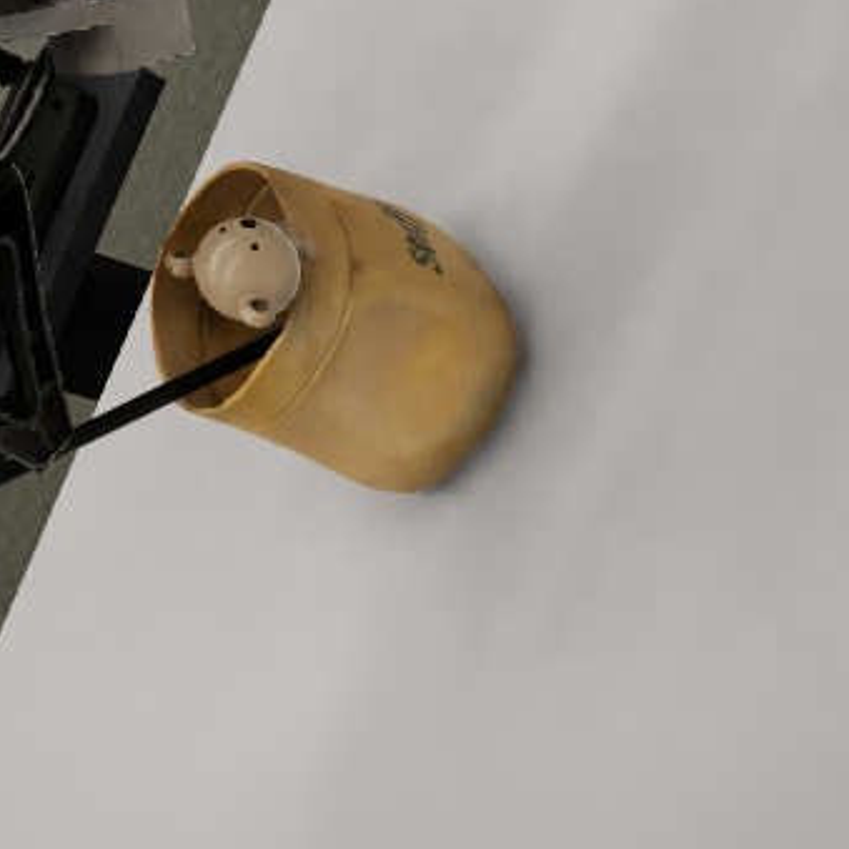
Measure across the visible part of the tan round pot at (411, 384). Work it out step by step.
Real span: about 7.6 cm
Edges: (280, 447), (386, 200)
Span in the image = sqrt((386 - 280)^2 + (447 - 200)^2) = 269 px
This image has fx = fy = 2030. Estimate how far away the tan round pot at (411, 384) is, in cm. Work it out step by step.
Distance from the camera = focal length * real span / span in the image = 2030 * 7.6 / 269 = 57.4 cm
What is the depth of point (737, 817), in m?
0.46
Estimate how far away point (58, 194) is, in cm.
80.9
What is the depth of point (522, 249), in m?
0.58
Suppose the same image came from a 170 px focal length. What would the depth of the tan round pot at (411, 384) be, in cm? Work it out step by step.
Distance from the camera = focal length * real span / span in the image = 170 * 7.6 / 269 = 4.8 cm
